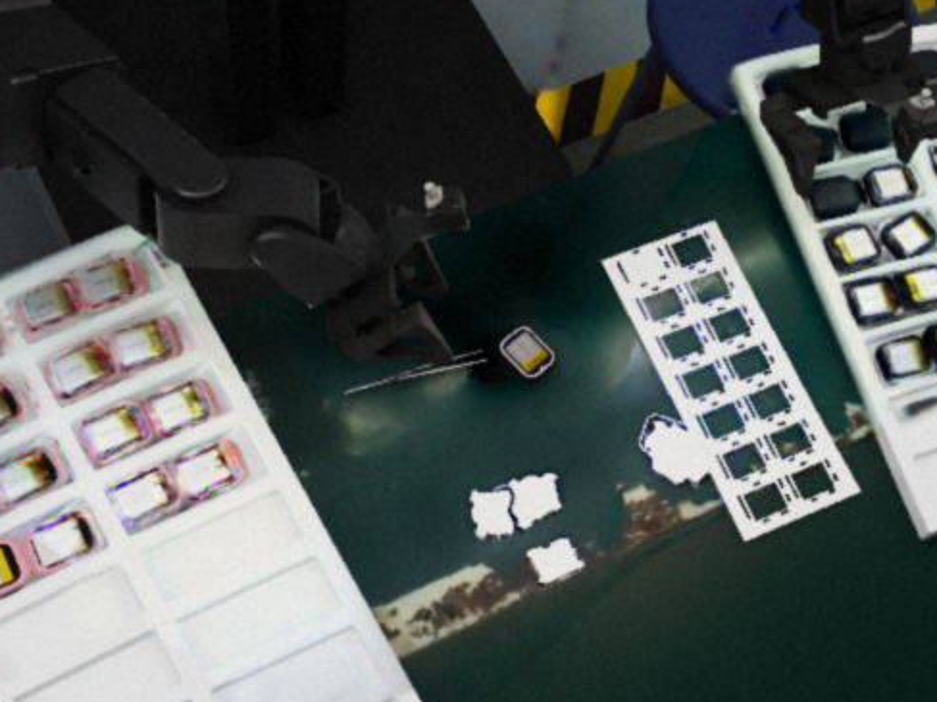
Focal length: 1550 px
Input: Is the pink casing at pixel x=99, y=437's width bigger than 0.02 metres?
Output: Yes.
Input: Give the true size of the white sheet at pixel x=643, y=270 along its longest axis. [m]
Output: 0.28 metres or so.
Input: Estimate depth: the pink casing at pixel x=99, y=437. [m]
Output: The pink casing at pixel x=99, y=437 sits about 1.18 metres away.
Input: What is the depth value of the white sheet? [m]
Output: Around 1.39 metres.
